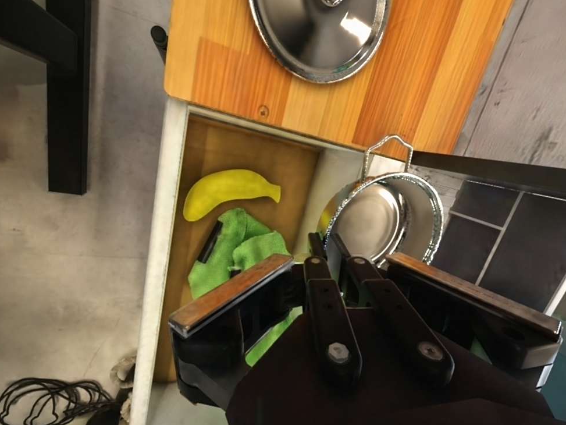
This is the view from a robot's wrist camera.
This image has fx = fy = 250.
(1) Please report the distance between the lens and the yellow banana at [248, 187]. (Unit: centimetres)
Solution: 24.1
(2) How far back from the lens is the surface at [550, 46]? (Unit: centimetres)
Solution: 17.9
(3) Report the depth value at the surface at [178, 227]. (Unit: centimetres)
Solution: 25.9
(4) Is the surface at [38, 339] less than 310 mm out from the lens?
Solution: No.
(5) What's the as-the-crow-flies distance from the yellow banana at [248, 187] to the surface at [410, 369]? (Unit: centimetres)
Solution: 19.8
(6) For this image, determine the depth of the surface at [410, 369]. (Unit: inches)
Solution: 2.7
